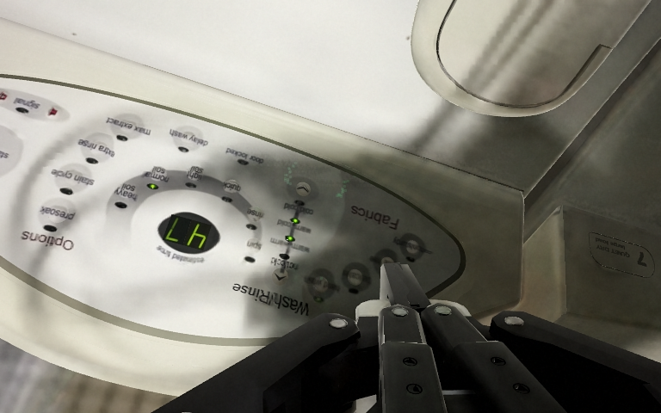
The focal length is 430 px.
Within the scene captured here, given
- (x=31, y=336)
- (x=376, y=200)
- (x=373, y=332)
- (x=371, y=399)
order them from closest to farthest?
1. (x=373, y=332)
2. (x=31, y=336)
3. (x=376, y=200)
4. (x=371, y=399)

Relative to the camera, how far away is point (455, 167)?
0.325 meters

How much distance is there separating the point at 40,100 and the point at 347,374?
0.253 meters

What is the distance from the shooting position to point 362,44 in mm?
270

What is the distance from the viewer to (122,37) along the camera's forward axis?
0.275m

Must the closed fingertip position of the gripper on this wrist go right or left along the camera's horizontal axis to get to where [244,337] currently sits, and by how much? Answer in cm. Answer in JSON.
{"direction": "left", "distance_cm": 7.4}

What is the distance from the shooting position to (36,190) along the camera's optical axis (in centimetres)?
23.8

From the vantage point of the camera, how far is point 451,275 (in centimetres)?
29.1

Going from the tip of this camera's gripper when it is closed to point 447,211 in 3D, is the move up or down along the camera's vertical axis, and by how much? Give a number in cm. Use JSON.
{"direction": "up", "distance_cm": 2.8}

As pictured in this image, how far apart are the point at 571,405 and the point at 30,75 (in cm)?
31.6

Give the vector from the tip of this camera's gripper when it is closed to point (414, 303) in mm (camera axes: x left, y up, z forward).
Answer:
(-1, 2, -36)

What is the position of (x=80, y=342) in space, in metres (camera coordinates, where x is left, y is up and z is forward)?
(0.130, -0.071, 0.223)

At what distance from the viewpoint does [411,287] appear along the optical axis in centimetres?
14.3

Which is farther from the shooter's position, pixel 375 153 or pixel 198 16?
pixel 375 153

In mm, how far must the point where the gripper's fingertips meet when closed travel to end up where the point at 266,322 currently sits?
108

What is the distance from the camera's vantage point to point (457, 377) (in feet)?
0.327

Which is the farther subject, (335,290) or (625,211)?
(625,211)

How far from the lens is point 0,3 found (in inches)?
10.44

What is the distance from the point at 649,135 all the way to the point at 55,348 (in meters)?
0.399

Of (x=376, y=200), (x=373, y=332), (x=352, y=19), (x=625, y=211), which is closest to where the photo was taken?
(x=373, y=332)

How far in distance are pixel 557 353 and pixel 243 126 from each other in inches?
9.10

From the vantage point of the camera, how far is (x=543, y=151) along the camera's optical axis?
31.2 centimetres

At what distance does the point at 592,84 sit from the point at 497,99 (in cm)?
6.3

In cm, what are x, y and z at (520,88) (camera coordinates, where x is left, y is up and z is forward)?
(-12.0, 7.5, 27.0)

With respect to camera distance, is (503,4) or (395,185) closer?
(503,4)

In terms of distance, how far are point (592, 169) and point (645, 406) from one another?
277 millimetres

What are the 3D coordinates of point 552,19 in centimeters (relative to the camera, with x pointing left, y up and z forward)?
(-12.6, 10.6, 24.2)
